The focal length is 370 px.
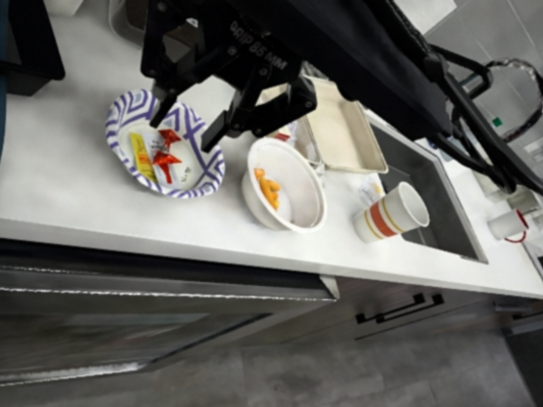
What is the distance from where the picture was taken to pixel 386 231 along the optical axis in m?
0.662

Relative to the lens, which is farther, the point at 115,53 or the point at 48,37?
the point at 115,53

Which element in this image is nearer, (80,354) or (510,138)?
(80,354)

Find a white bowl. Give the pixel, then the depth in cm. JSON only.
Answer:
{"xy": [307, 191], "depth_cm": 58.1}

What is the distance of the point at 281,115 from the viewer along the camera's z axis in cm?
29.3

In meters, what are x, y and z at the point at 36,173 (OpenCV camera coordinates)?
(-0.221, -0.028, 0.345)

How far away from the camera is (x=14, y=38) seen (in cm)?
39.6

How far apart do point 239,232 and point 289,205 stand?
0.127 m

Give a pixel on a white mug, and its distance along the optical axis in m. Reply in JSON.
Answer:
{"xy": [514, 226], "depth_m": 1.349}

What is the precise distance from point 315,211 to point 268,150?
116mm

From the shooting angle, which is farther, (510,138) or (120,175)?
(510,138)

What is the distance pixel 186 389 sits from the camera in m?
1.215

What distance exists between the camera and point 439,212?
4.371ft

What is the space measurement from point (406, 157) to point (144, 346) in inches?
41.46

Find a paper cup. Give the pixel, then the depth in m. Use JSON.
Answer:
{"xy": [380, 217], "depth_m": 0.656}

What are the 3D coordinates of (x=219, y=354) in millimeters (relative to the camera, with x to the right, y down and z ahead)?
(-191, 557, 1355)

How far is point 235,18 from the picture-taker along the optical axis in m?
0.230

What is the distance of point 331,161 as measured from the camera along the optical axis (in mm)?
742

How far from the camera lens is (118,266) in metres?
0.414

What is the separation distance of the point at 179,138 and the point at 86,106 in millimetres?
114
